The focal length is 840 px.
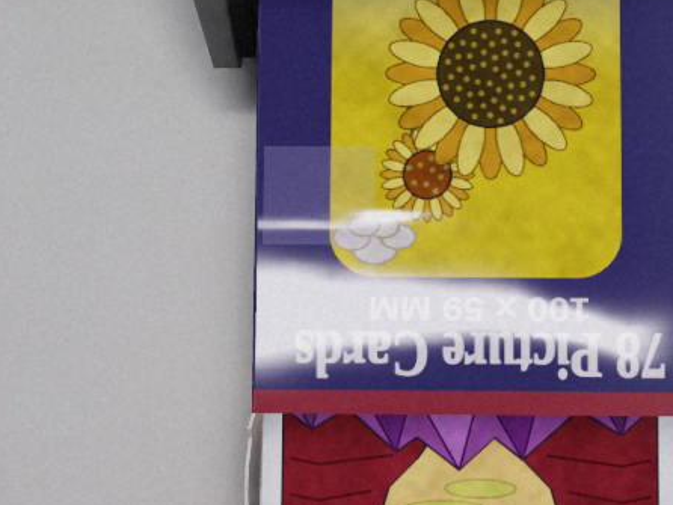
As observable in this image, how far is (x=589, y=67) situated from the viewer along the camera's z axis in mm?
111

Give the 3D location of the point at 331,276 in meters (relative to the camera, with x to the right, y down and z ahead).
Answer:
(-0.001, 0.003, 0.110)

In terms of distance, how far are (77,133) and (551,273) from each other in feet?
0.27

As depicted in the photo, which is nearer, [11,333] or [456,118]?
[456,118]

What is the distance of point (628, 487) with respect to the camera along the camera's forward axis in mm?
114

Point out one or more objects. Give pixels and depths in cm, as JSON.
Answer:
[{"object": "tarot card box", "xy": [494, 169], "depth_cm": 11.0}]

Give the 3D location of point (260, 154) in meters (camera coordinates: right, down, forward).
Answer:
(-0.010, -0.013, 0.112)

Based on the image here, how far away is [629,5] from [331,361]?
0.202ft

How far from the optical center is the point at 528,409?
10.6cm

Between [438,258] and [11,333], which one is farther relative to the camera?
[11,333]

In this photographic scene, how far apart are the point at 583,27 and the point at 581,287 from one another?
0.113ft

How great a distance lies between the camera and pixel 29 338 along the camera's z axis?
14.1cm

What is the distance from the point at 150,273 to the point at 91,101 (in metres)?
0.03

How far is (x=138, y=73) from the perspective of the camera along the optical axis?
14.5 centimetres

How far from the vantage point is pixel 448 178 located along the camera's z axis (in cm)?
11.0

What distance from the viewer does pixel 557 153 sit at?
11.0cm

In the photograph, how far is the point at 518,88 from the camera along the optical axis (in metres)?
0.11
